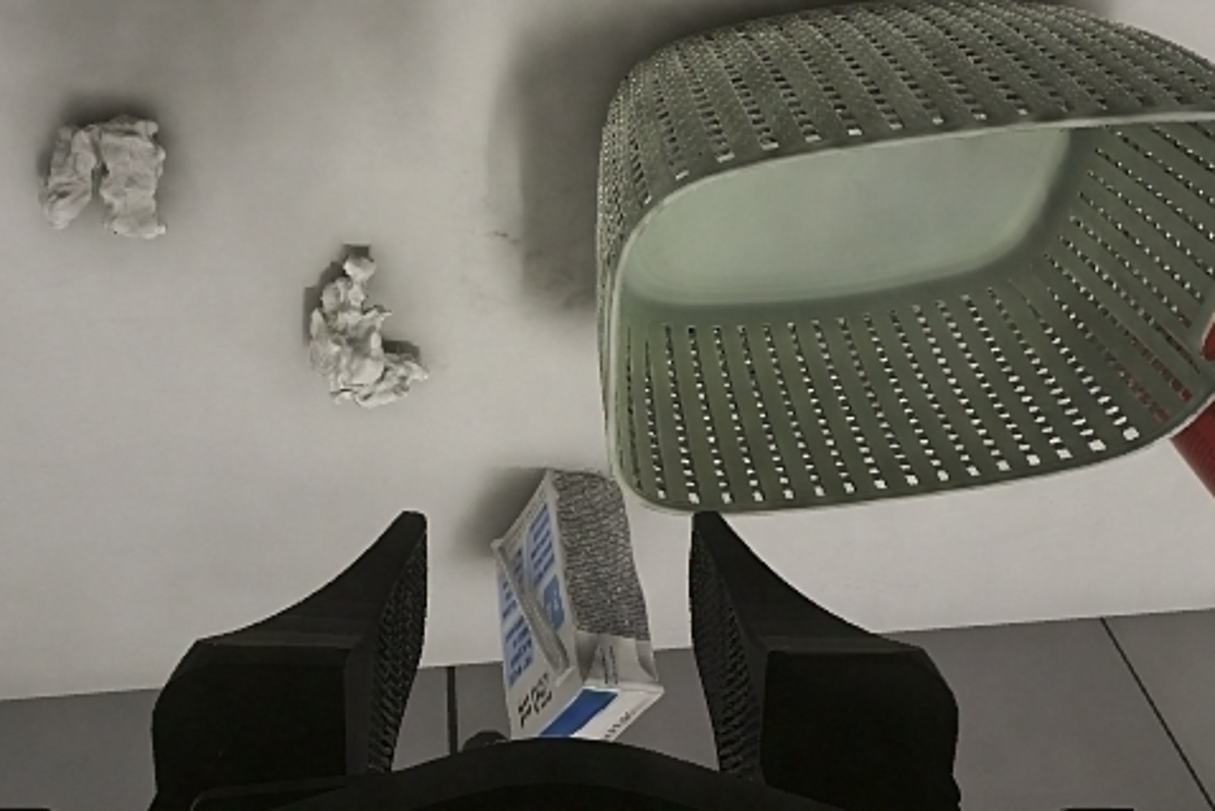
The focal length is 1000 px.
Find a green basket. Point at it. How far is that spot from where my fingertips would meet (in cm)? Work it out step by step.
Where the fingertips would meet: pixel (557, 563), depth ≈ 19.9 cm
Green basket: pixel (873, 105), depth ≈ 26.7 cm
Ahead = object depth - fingertip depth = 26.7 - 19.9 = 6.8 cm
Right of the fingertips ≈ 8.4 cm
Down from the fingertips ≈ -10.2 cm
Straight-line distance = √(ahead² + right² + down²) = √(6.8² + 8.4² + (-10.2)²) = 14.9 cm
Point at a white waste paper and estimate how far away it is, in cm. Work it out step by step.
Position in the image: (374, 372)
Opposite edges: (327, 285), (386, 402)
Apparent size = √((386 - 327)² + (402 - 285)²) = 131 px
Actual size ≈ 5.1 cm
Distance from the camera = focal length · actual size / apparent size = 1000 · 5.1 / 131 = 38.9 cm
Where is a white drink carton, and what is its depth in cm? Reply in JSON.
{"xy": [580, 677], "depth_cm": 38.9}
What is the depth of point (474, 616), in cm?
53.8
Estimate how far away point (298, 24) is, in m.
0.32
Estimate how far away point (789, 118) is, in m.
0.27
